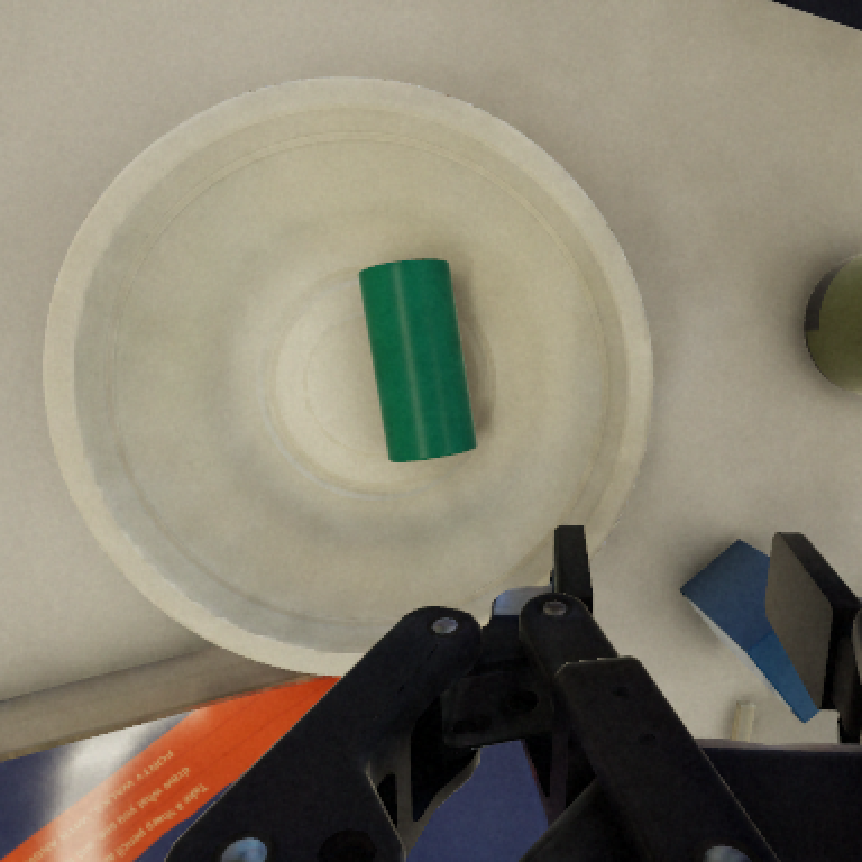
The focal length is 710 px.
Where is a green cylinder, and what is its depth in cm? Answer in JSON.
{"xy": [418, 389], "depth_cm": 21.4}
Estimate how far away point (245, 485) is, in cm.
22.9
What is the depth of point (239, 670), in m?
0.220
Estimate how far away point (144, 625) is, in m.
0.240
